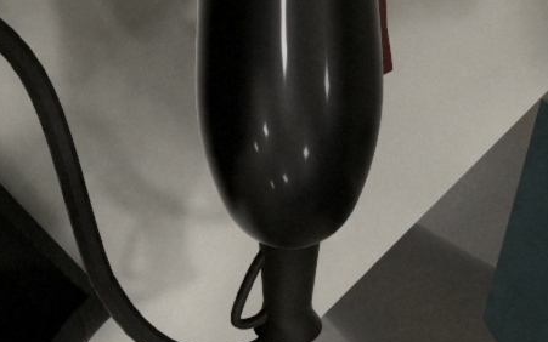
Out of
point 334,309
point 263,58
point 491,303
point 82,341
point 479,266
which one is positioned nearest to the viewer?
point 491,303

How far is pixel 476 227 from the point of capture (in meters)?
0.86

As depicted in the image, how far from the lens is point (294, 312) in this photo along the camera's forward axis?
0.515ft

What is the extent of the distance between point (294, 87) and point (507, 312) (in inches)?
2.49

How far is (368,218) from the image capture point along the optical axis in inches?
9.49

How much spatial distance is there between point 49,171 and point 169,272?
0.180 ft

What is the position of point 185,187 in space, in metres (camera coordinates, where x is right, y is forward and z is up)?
(-0.031, 0.215, -0.006)

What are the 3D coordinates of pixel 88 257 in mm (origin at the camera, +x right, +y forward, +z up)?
(-41, 135, -19)

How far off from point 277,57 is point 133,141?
0.10 meters

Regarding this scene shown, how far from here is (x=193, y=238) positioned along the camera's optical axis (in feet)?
0.72

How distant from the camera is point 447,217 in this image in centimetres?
84.5

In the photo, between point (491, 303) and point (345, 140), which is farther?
point (345, 140)

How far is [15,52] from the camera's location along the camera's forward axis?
120mm

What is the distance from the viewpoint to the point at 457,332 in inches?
19.66

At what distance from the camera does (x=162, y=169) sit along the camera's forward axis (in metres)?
0.21

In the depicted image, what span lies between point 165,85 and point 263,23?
9.5 centimetres

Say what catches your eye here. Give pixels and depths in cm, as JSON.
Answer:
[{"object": "black hair dryer power cord", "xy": [78, 204], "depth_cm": 13.4}]

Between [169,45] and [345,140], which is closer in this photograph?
[345,140]
